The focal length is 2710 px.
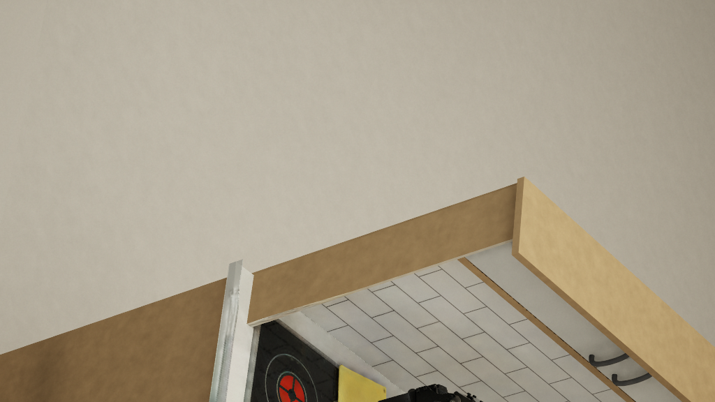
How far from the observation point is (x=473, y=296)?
11.291 feet

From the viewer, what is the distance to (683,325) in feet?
11.292

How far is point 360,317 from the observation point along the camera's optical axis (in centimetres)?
350.8

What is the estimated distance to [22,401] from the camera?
3.590m

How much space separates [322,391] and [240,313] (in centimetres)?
17.0

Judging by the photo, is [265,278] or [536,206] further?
[265,278]

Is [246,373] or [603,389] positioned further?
[603,389]

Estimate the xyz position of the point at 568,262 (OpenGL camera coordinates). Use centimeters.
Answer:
(25.3, -7.4, -324.8)

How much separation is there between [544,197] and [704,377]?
0.374 metres

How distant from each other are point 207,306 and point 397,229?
0.290 meters

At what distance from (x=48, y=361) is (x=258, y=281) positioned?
1.135 ft

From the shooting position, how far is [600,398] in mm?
3616

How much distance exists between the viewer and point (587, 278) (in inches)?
128.93

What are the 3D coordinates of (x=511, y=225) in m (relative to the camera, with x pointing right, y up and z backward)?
(0.182, -0.028, -3.205)

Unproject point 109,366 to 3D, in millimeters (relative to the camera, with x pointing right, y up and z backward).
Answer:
(-320, -214, -3514)

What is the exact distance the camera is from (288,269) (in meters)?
3.414

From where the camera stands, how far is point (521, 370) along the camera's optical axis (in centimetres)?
357.8

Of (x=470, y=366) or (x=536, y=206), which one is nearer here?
(x=536, y=206)

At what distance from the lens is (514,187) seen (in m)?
3.231

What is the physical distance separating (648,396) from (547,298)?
25.6cm

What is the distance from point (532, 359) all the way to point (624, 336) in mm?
266
